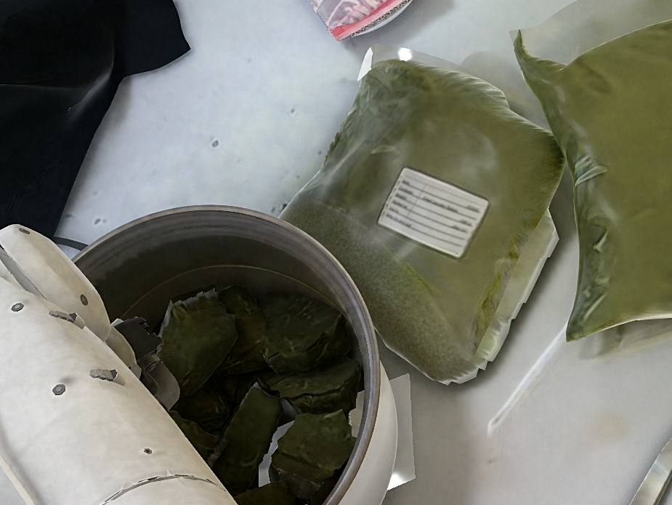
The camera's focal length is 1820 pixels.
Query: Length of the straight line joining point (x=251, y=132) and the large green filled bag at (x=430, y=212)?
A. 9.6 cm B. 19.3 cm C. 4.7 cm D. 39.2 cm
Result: B
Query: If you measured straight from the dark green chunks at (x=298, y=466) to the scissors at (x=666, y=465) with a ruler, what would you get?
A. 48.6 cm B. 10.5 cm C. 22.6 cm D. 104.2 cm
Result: C
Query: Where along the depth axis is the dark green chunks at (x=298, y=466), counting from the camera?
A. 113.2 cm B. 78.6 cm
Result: A
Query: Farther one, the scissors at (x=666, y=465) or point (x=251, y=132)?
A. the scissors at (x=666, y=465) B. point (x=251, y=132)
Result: B
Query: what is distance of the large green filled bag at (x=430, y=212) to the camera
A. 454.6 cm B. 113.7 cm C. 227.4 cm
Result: B
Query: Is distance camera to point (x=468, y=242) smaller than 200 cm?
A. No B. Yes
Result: B
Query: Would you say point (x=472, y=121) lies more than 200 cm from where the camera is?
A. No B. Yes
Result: A
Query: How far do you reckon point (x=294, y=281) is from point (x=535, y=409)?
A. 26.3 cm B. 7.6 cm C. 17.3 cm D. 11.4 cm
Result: C
